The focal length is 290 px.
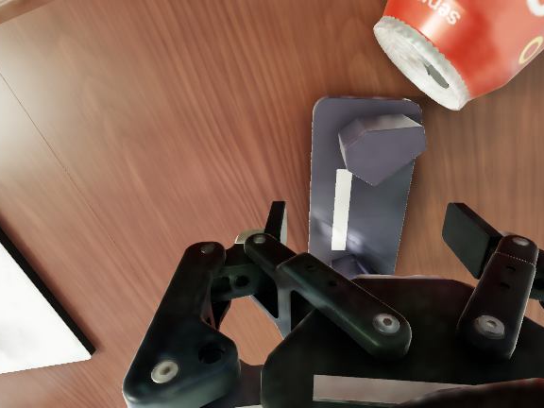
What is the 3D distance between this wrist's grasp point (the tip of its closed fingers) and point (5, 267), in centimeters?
26.5

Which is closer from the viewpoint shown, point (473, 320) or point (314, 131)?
point (473, 320)

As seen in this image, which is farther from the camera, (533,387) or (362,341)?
(362,341)

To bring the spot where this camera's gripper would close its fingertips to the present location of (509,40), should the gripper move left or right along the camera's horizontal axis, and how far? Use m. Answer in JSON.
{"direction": "right", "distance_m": 0.031}

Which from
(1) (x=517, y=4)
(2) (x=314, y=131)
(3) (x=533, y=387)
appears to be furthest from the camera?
(2) (x=314, y=131)

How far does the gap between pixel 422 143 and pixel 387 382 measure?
10.3cm

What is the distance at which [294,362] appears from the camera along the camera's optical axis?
0.067 m

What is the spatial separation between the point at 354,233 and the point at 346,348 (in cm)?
12.5

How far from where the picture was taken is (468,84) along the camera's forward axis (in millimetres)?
108

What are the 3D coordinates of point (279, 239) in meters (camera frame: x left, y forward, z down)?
(-0.004, 0.121, 0.015)

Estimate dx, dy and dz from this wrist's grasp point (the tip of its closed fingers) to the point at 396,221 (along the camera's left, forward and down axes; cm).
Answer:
(-2.9, 1.6, 1.0)

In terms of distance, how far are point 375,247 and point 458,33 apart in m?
0.130

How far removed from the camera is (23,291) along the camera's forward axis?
0.251 metres

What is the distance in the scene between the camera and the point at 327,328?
0.075 m

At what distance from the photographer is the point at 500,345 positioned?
2.36 inches

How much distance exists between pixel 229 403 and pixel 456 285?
72 millimetres

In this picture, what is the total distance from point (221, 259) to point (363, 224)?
0.110 m

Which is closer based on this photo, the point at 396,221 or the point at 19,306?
the point at 396,221

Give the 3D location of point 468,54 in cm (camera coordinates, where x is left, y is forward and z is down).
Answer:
(-7.2, 9.9, -5.5)

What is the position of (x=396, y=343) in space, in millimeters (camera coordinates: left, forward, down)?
(-28, 62, 31)

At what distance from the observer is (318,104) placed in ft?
0.515

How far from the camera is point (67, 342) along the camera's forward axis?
272 millimetres

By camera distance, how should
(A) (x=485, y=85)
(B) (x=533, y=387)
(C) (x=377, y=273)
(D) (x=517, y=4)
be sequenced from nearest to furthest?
(B) (x=533, y=387), (D) (x=517, y=4), (A) (x=485, y=85), (C) (x=377, y=273)

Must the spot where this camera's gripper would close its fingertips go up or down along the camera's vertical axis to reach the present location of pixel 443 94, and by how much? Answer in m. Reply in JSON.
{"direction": "up", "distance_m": 0.058}

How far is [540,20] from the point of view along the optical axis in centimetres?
9.1

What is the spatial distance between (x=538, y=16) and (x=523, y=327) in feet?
0.334

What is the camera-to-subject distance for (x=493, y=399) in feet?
0.100
